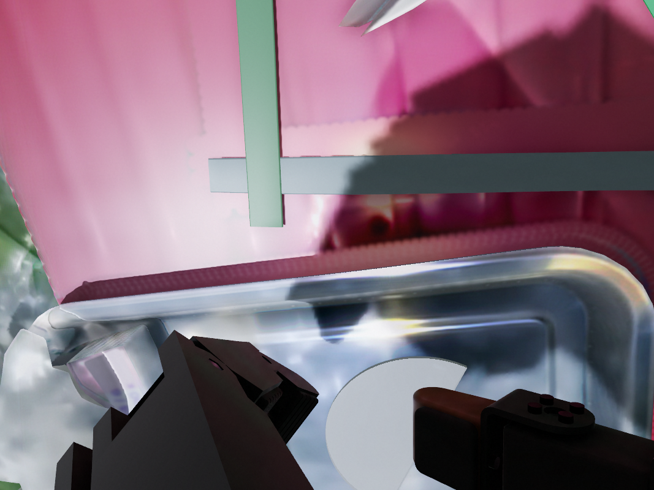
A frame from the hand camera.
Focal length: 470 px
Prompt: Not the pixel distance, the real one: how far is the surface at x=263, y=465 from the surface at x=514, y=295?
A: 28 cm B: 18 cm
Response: B

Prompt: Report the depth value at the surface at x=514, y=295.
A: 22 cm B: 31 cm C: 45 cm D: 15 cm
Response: A

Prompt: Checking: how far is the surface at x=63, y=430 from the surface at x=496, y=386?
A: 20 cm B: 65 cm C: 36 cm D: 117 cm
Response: A

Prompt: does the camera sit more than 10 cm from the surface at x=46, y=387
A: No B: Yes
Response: B

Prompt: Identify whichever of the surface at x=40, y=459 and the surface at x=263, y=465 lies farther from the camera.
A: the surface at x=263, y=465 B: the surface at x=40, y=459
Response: B

